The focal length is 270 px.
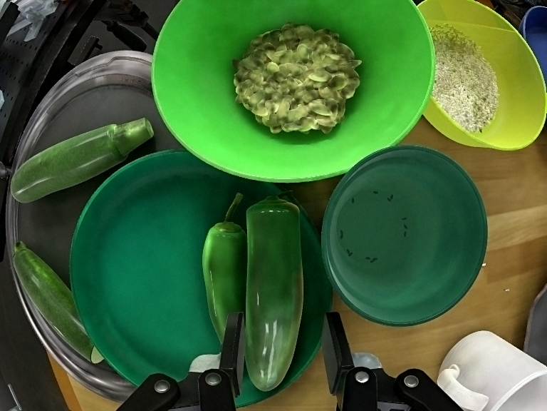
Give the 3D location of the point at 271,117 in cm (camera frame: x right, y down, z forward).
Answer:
(-0.2, -5.9, 17.6)

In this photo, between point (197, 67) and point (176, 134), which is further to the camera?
point (197, 67)

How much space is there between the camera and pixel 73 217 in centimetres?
21.8

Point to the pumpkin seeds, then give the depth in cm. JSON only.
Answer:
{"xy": [312, 101], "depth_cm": 17.0}

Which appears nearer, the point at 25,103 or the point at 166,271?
the point at 166,271

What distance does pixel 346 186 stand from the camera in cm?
11.8

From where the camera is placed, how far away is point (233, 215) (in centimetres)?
17.7

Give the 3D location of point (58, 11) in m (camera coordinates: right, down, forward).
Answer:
(-0.300, -0.270, 0.226)

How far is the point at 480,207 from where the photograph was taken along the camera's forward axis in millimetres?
93

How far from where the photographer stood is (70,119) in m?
0.22

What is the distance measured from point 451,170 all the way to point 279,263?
0.09 m

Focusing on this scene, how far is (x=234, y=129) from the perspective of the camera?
176 millimetres

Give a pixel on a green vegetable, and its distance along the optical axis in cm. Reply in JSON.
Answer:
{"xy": [274, 292], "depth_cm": 13.1}

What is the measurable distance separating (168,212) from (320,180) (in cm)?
10.7

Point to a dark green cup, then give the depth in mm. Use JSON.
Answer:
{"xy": [418, 209], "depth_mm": 153}

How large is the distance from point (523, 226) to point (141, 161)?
29.2 cm

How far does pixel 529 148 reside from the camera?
0.16 m

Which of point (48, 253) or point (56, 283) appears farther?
point (48, 253)

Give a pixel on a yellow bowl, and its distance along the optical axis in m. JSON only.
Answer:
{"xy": [514, 56], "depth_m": 0.132}

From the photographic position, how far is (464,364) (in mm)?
138

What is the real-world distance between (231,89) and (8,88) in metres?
0.37
